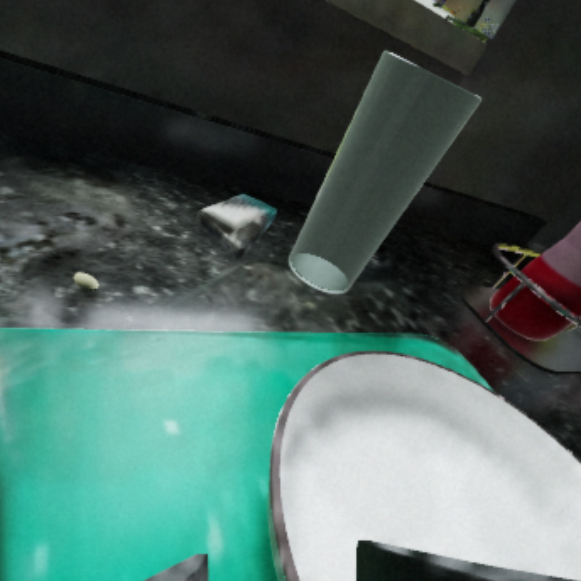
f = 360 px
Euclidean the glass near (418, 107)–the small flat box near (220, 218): 153 mm
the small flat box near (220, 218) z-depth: 322 mm
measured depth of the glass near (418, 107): 258 mm
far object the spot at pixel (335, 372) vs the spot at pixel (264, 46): The spot at pixel (264, 46)
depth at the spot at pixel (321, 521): 136 mm
